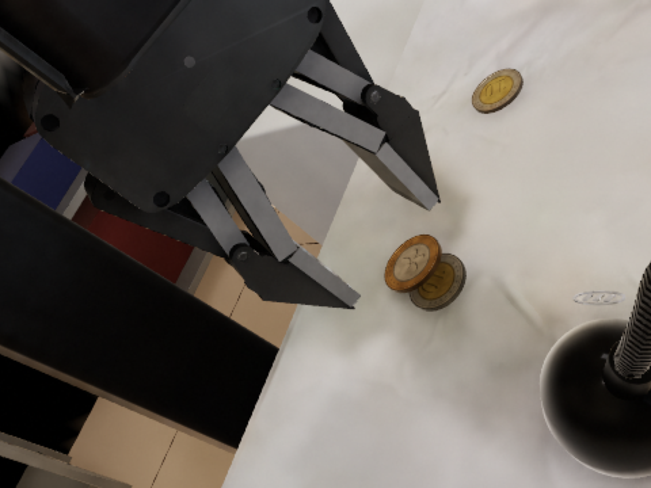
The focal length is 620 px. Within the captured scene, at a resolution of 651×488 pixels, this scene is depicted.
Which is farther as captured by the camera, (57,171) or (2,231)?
(57,171)

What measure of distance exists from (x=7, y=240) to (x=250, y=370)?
0.347 meters

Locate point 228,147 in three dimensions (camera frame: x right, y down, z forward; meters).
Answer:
(-0.028, -0.028, 0.179)

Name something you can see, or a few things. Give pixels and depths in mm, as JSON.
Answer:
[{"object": "black gooseneck stand", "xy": [623, 419], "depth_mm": 155}, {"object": "gold rimmed coin", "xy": [418, 267], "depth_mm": 262}]

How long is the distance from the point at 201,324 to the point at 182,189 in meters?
0.642

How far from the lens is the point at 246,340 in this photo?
845mm

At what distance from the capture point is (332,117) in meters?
0.205

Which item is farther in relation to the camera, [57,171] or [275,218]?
[57,171]

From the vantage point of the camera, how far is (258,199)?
0.670ft

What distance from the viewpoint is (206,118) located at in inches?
6.83

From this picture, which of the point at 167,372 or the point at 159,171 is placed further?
the point at 167,372

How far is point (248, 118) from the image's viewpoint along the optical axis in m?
0.179

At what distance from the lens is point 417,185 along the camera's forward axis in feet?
0.760

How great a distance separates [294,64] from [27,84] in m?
0.077

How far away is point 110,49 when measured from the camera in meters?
0.068

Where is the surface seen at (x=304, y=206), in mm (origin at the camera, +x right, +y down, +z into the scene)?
(-38, -69, 1142)

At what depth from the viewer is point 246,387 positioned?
2.764 feet

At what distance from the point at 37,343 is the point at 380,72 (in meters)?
0.530
